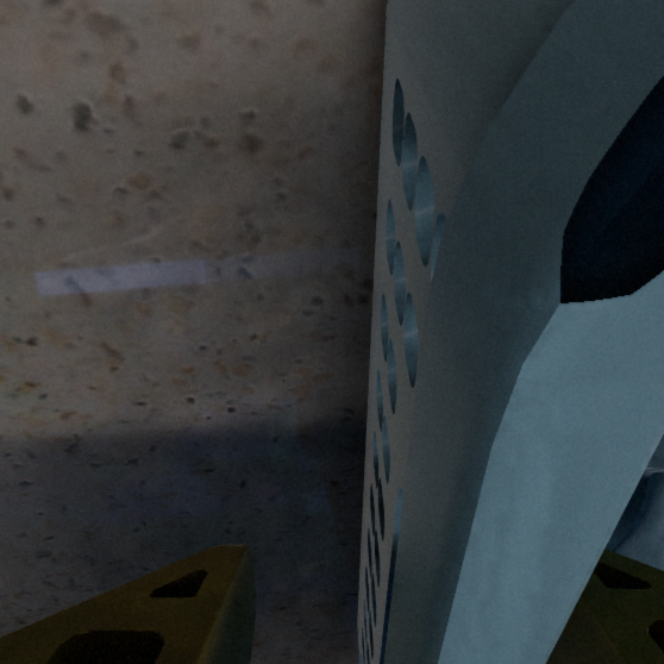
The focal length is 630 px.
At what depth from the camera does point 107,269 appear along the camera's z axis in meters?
0.11

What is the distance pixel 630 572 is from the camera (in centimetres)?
7.4

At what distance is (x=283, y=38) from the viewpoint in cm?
9.1

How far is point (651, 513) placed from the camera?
12.2 centimetres

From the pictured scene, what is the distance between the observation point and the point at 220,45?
0.296 ft

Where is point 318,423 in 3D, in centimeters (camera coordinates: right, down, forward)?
(-0.3, 2.0, 13.8)

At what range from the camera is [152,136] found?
9.7 centimetres

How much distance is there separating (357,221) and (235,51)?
1.27 inches

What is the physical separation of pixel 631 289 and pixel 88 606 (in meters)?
0.07

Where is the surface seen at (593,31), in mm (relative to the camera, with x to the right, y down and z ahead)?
(7, -8, 18)

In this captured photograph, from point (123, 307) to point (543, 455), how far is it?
10.4 cm

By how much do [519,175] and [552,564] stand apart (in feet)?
0.05

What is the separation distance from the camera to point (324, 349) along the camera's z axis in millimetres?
126

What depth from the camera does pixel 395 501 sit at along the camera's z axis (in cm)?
8.2

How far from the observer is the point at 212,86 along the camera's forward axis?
9.3cm

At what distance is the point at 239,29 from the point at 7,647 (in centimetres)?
8.0

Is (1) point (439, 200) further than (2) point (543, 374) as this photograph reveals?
Yes

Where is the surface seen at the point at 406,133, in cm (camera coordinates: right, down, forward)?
(0.8, -2.1, 6.9)

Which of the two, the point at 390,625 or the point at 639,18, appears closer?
the point at 639,18
